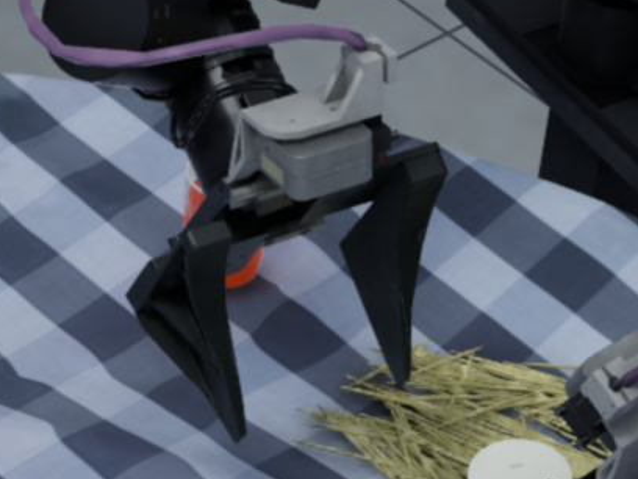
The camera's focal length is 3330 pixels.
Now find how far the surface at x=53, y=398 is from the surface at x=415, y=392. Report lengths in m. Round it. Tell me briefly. Approximately 0.2 m.
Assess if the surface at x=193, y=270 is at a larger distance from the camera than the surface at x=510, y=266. No.
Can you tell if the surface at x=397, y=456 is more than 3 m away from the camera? No.
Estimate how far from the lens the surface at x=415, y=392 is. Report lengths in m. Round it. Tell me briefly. The depth is 1.8 m.
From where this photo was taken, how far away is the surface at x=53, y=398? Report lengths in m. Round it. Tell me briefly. I'd estimate 1.8 m.
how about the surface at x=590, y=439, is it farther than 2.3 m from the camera No.
